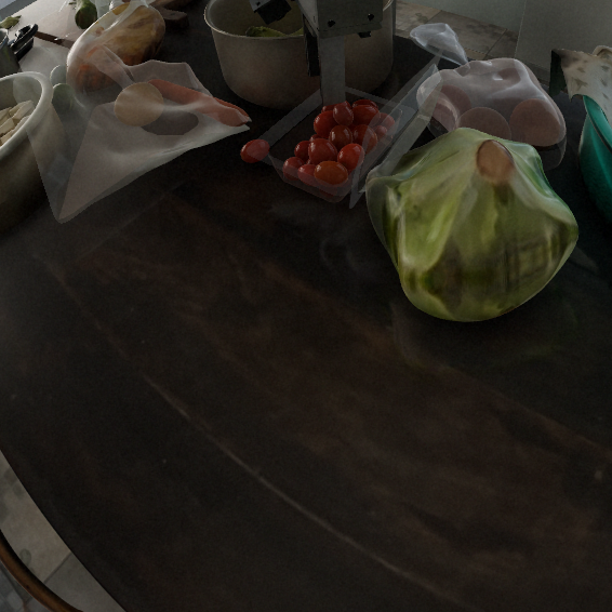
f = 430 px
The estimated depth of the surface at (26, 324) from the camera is 35.0 cm.
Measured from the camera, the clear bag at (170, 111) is 40.6 cm away.
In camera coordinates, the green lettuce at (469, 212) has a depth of 26.1 cm.
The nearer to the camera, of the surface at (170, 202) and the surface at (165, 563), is the surface at (165, 563).
